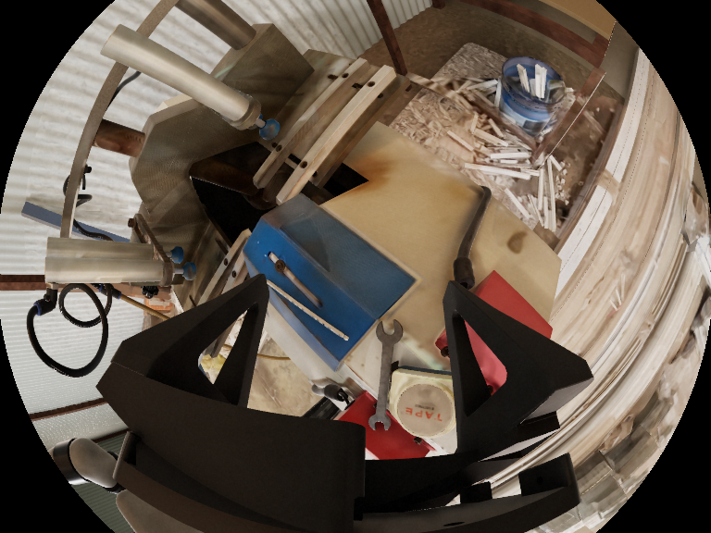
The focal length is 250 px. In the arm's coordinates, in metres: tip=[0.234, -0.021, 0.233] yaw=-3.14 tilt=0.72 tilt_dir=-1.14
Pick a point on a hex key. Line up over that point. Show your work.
Hex key: at (331, 328)
Spot straight below the gripper: (406, 278)
Error right in the image ~ -0.062 m
Error up in the image ~ -0.051 m
Image right, in the arm's axes = (cos(yaw), sin(yaw)) = (cos(-3.14), sin(-3.14)) = (-1.000, -0.002)
Image up, in the arm's axes = (-sin(yaw), cos(yaw)) = (0.002, -1.000)
Move = error right * image right + error up * image up = -0.062 * (-1.000, -0.002) + (-0.051) * (0.002, -1.000) = (0.062, 0.051) m
New position = tip + move = (0.234, -0.021) + (0.062, 0.051) = (0.296, 0.030) m
Distance to move = sqrt(0.062**2 + 0.051**2) = 0.080 m
Already lined up (within 0.02 m)? 0.080 >= 0.02, so no
